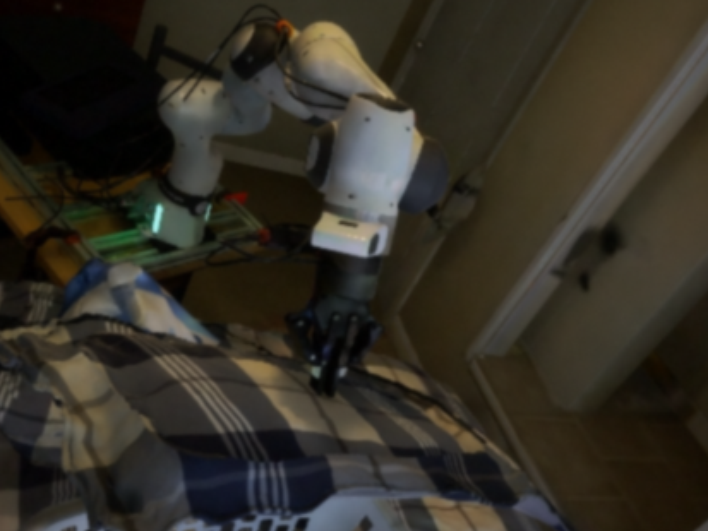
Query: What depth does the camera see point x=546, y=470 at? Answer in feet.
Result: 7.4
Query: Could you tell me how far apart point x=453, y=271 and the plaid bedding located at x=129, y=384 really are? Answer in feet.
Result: 7.0
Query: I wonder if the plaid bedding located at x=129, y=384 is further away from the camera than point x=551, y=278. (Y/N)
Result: N
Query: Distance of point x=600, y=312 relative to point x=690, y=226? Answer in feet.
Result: 1.3
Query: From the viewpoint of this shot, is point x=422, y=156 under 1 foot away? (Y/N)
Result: N
